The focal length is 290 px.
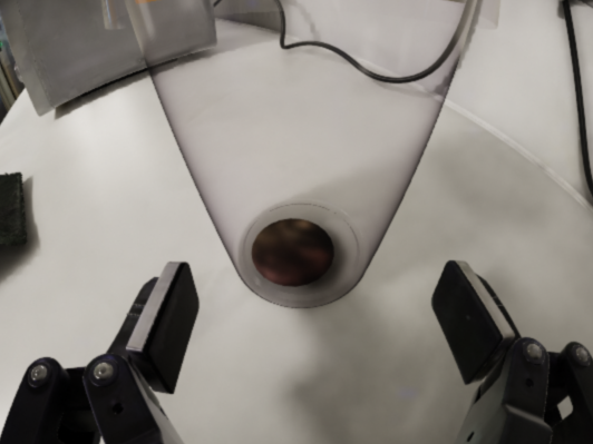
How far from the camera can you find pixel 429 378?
107mm

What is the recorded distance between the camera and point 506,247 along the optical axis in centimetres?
15.1

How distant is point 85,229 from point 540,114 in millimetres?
387

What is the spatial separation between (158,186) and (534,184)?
0.306 meters

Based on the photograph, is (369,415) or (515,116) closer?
(369,415)

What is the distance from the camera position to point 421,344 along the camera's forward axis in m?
0.118

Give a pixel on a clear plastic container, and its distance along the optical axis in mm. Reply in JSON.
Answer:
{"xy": [243, 82], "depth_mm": 44}

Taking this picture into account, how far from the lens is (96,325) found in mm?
120

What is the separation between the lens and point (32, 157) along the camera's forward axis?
0.763ft

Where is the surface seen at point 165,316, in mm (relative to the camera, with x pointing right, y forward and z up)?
(-34, 67, -25)

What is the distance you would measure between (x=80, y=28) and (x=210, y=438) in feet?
1.445

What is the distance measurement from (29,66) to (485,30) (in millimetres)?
523

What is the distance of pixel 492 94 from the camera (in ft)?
0.733

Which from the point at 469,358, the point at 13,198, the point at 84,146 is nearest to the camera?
the point at 469,358

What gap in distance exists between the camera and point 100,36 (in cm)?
26.4

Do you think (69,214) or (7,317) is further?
(69,214)

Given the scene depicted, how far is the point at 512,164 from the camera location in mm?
209

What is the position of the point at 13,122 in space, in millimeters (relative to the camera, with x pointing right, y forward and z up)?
(-512, 324, 183)
